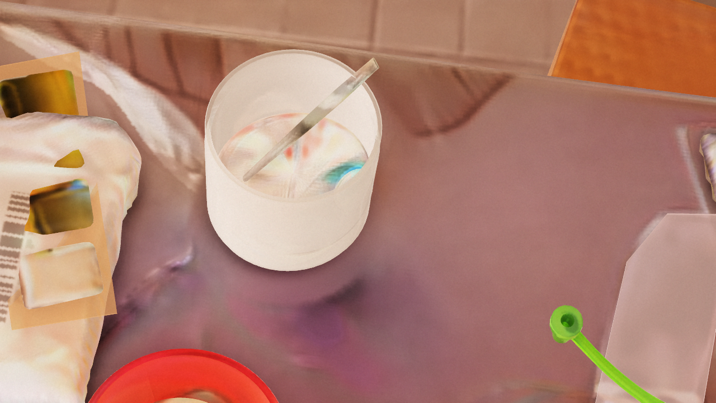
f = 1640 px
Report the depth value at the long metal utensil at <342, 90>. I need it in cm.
84.9
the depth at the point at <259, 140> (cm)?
89.3
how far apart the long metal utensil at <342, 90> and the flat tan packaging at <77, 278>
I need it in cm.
16.8
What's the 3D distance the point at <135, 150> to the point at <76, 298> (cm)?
10.0
